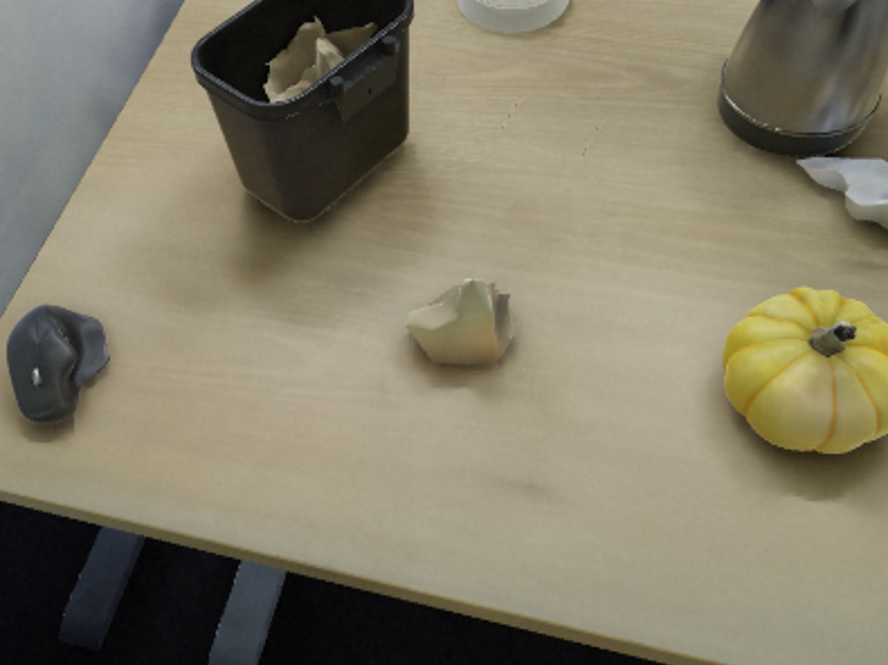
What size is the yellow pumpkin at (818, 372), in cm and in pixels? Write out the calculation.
True size ≈ 12.3 cm
Opposite edges: (755, 429), (880, 319)
Apparent size = sqrt((880 - 755)^2 + (429 - 319)^2) = 167 px
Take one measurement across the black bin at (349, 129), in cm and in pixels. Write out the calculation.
True size ≈ 19.9 cm
Opposite edges: (229, 148), (413, 19)
Apparent size = sqrt((413 - 229)^2 + (148 - 19)^2) = 225 px
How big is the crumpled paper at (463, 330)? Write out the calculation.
True size ≈ 7.9 cm
Opposite edges: (427, 354), (507, 303)
Apparent size = sqrt((507 - 427)^2 + (354 - 303)^2) = 95 px
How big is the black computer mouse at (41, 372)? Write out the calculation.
True size ≈ 10.5 cm
Opposite edges: (18, 408), (81, 314)
Apparent size = sqrt((81 - 18)^2 + (408 - 314)^2) = 113 px
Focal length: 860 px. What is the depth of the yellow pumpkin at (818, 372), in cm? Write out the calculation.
Depth = focal length * true size / apparent size = 860 * 12.3 / 167 = 63.3 cm
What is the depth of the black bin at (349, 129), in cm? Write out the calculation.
Depth = focal length * true size / apparent size = 860 * 19.9 / 225 = 76.1 cm
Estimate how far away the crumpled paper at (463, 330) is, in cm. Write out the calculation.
Depth = focal length * true size / apparent size = 860 * 7.9 / 95 = 71.5 cm
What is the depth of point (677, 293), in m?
0.74
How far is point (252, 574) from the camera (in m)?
1.46
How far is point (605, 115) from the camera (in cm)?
87.1
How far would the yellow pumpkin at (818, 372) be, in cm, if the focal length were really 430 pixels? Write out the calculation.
Depth = focal length * true size / apparent size = 430 * 12.3 / 167 = 31.7 cm
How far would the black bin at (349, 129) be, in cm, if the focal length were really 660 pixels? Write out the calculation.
Depth = focal length * true size / apparent size = 660 * 19.9 / 225 = 58.4 cm
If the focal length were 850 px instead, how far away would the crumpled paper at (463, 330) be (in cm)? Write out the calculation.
Depth = focal length * true size / apparent size = 850 * 7.9 / 95 = 70.7 cm
